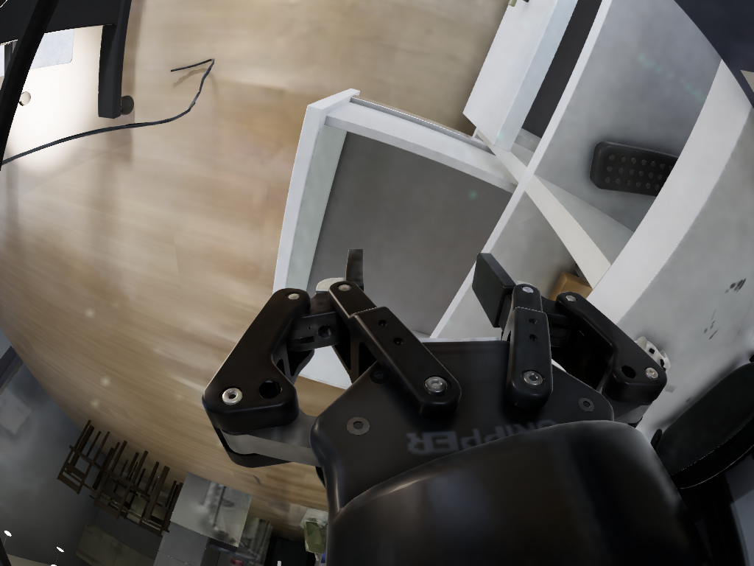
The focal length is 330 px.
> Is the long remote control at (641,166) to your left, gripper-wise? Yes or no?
No.
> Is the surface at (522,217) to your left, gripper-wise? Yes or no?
No.
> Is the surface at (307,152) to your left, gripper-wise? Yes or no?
Yes.
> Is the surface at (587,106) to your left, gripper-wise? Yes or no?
No.
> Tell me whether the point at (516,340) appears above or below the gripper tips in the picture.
Below.
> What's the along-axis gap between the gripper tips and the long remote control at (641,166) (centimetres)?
10.9
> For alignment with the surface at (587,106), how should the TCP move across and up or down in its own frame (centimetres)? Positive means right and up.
[18.3, 10.6]
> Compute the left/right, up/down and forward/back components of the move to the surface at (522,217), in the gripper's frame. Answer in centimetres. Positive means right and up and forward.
[13.6, -2.0, 15.6]
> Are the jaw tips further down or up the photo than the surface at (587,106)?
Down.
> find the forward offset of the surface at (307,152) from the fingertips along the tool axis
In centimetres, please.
21.2
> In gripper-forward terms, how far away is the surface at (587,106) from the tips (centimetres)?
13.1
